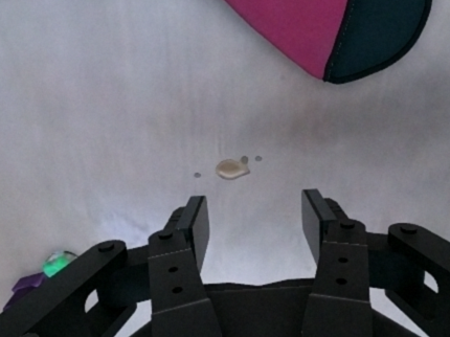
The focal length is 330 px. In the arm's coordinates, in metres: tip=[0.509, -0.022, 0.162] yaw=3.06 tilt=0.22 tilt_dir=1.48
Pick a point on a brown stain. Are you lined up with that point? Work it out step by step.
Brown stain: at (232, 171)
Going straight down, the gripper lands at: (249, 120)
Offset right in the image ≈ -0.017 m
Offset up in the image ≈ -0.045 m
Image right, in the arm's axes = (cos(yaw), sin(yaw)) = (cos(3.06), sin(3.06)) = (-0.997, 0.082)
Image up, in the arm's axes = (-sin(yaw), cos(yaw)) = (-0.082, -0.997)
Move = offset right · image right + offset up · image up = -0.017 · (-0.997, 0.082) + (-0.045) · (-0.082, -0.997) = (0.021, 0.043) m
New position = tip + move = (0.509, -0.022) + (0.021, 0.043) = (0.530, 0.021) m
Length of the move = √(0.021² + 0.043²) = 0.048 m
Lined up (within 0.02 m)? 0.048 ≥ 0.02, so no
